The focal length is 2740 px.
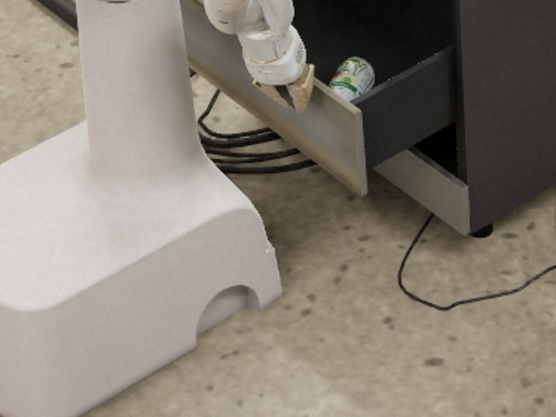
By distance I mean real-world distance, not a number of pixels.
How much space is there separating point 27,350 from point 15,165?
0.373 m

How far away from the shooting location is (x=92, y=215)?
4.337m

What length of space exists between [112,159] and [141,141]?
0.065 meters

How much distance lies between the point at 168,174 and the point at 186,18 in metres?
0.301

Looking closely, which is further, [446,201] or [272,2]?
[446,201]

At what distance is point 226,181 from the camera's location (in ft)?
14.466

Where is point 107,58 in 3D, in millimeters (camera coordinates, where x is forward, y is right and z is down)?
(4199, -261, -230)

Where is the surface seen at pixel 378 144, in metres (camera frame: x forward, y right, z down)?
(4.293, 0.157, -0.100)

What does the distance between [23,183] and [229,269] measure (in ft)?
1.183

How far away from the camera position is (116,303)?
4.263 m

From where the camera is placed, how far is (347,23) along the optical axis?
4.593 m

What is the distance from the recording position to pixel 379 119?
4265mm

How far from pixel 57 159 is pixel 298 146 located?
0.399 meters

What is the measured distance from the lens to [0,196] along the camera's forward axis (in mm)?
4388

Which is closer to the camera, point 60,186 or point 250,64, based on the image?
point 250,64

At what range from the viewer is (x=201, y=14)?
4.439m

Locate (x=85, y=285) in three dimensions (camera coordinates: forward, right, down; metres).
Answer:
(4.209, -0.295, 0.119)

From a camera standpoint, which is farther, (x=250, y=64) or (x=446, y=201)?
(x=446, y=201)

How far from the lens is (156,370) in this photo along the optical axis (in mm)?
4388

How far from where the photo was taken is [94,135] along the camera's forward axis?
4.324 m

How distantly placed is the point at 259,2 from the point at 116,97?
13.52 inches
